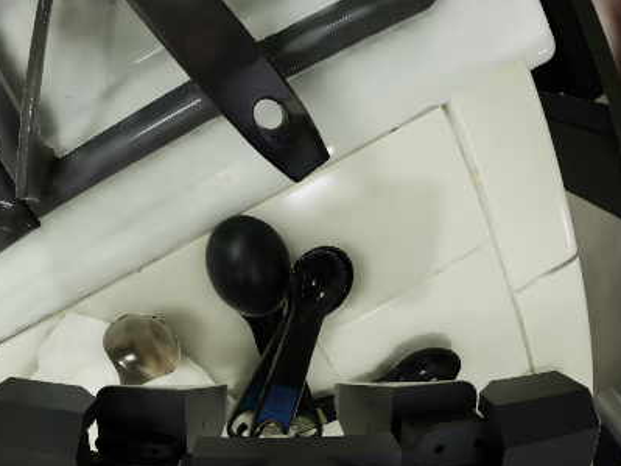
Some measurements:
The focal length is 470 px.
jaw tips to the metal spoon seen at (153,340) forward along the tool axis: 3.0 centimeters
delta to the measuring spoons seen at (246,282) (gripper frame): 1.6 centimeters to the left, 4.9 centimeters up, 0.9 centimeters forward
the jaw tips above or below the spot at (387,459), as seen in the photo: above
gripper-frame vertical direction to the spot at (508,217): up
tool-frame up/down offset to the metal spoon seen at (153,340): 1.4 centimeters up
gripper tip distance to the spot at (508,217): 14.6 centimeters
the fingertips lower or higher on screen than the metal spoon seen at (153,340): lower
